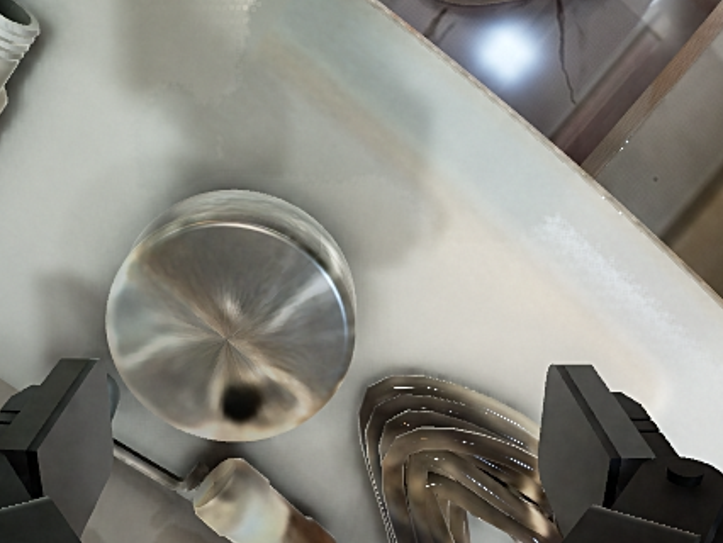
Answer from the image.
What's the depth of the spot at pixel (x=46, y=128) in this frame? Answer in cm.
19.1 centimeters.
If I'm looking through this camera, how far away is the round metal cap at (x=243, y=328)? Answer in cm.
18.9 centimeters.
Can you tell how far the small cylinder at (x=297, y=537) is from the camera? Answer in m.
0.215 meters.
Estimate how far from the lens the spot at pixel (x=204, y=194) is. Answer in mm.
196 millimeters.
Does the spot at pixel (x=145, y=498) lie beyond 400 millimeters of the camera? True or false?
False.
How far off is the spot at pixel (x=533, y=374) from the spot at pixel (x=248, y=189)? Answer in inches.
3.3 inches.
